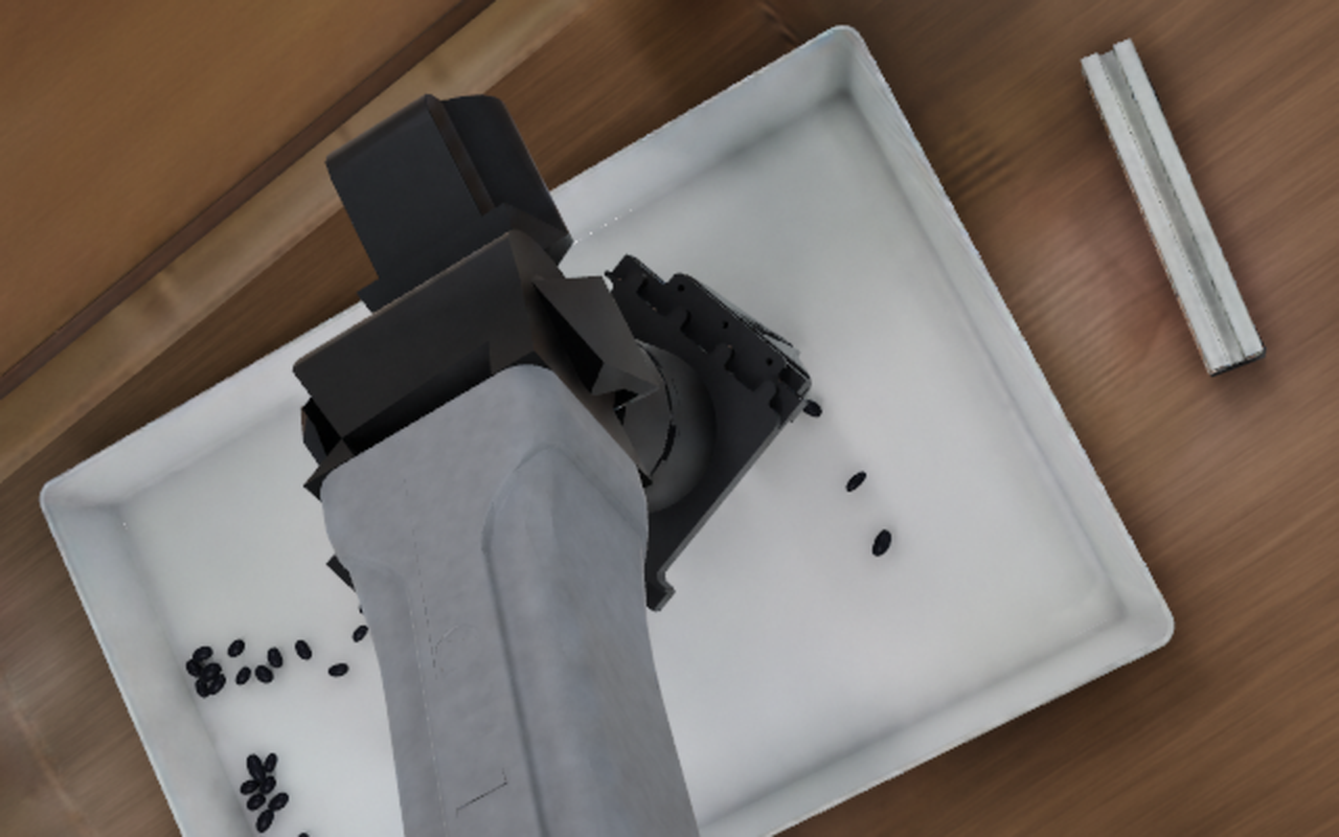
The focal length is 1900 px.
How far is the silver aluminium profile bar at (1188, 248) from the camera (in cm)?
68.9
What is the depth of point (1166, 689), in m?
0.696
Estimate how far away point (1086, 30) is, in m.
0.717
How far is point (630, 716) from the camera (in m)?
0.397
